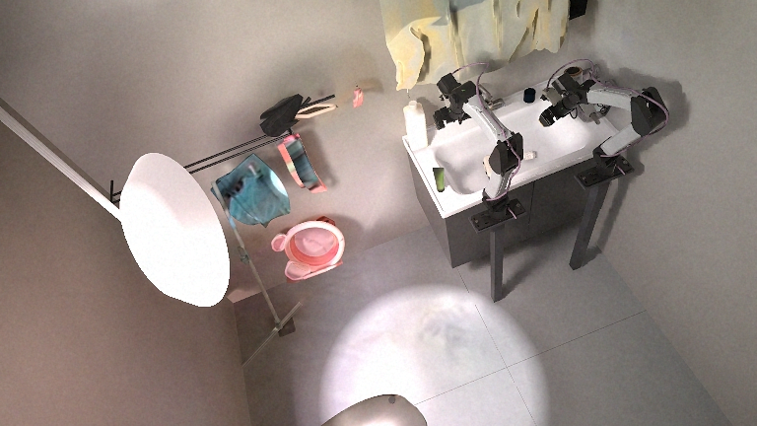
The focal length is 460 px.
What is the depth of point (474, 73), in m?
1.81
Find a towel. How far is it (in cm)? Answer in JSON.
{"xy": [294, 142], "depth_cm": 175.5}
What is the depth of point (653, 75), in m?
1.60
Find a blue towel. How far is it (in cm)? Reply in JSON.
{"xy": [263, 201], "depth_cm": 202.7}
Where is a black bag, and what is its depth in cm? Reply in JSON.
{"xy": [284, 117], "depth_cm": 175.9}
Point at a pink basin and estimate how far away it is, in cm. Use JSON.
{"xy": [299, 245], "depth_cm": 239.1}
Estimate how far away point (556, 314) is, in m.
2.34
